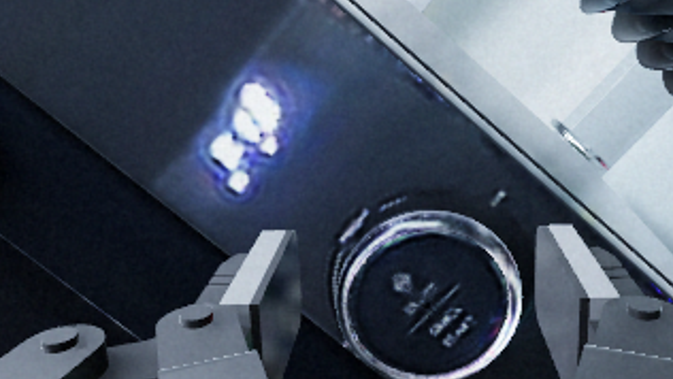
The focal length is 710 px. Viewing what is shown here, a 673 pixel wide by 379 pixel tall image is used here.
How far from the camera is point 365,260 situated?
0.564 ft

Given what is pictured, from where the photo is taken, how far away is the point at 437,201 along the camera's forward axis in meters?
0.178

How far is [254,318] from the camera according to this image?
0.394ft

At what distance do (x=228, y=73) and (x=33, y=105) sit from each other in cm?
5.1

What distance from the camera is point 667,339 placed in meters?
0.098

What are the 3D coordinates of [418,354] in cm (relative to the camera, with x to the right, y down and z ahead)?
(2.1, 4.1, 18.0)

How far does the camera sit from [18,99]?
0.182m

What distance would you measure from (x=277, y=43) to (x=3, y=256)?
0.074 m

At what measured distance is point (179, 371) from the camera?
0.294 ft

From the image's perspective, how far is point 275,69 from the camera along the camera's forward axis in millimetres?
172

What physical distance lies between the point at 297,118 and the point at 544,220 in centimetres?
6.7

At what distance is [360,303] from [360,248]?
0.047 ft

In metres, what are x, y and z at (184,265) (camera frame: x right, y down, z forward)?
(-0.039, 0.019, 0.190)

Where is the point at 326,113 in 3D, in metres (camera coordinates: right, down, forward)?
(-0.002, -0.019, 0.174)

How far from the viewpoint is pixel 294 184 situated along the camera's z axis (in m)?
0.180

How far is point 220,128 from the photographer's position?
0.178m
